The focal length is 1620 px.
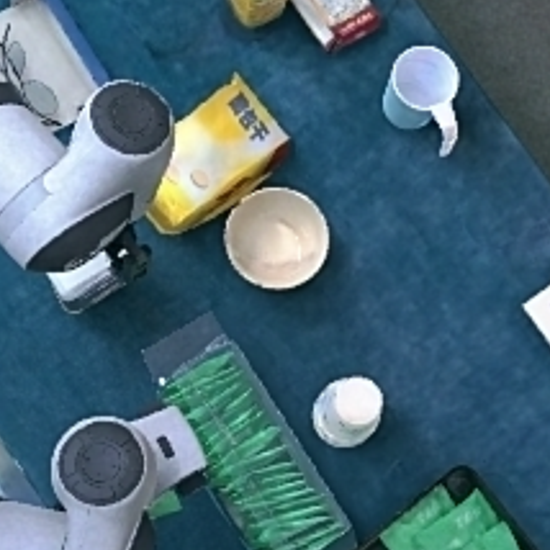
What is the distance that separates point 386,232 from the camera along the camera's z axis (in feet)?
6.325

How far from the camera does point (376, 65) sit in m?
1.971

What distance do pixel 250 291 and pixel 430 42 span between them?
1.265ft

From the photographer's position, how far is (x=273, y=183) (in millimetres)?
1928

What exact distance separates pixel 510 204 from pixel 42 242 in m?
0.755

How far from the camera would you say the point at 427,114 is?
1.878 m

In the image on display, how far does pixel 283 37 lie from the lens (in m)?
1.967

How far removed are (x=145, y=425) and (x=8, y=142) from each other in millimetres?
289

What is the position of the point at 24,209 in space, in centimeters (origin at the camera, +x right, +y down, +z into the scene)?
(-20.7, -5.5, 136.5)

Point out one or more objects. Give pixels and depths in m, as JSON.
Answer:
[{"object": "clear tea box", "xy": [268, 487], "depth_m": 1.709}, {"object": "light blue mug", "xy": [409, 80], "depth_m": 1.962}]

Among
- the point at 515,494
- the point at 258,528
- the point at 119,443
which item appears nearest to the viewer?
the point at 119,443

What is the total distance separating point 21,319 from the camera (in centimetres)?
186.7

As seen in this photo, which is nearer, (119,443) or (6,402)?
(119,443)

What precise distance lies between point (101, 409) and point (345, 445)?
0.278m

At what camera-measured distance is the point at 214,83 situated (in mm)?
1947

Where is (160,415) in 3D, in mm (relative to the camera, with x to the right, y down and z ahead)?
(-103, 126, 1491)

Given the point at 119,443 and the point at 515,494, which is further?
the point at 515,494

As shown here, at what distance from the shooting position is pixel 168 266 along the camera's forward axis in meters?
1.896
